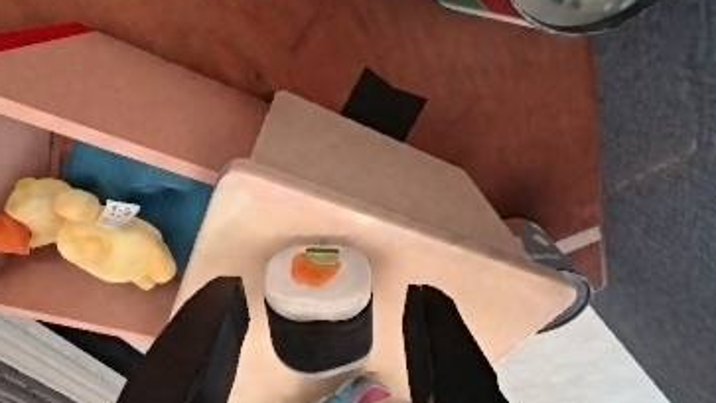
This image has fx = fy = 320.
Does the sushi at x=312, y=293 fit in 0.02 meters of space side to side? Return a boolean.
false
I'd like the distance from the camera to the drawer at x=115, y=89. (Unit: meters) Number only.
0.127
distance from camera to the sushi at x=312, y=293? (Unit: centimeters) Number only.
8.7
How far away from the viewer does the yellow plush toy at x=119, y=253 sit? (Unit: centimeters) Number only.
13.7
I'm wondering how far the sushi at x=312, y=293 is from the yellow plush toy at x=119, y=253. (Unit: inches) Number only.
3.9
